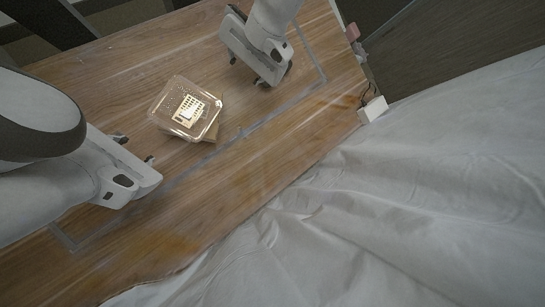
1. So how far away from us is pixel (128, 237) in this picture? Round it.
Around 51 cm.
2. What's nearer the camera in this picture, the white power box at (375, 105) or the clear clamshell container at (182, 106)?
Going with the clear clamshell container.
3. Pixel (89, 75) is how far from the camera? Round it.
Pixel (89, 75) sits about 49 cm away.
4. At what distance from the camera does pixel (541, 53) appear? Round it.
Roughly 44 cm.
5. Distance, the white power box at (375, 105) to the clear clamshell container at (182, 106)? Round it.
About 79 cm.
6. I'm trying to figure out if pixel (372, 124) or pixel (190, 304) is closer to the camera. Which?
Pretty sure it's pixel (190, 304).
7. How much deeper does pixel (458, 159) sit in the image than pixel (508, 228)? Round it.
Pixel (458, 159) sits 11 cm further back.
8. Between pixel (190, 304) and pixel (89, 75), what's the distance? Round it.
~69 cm
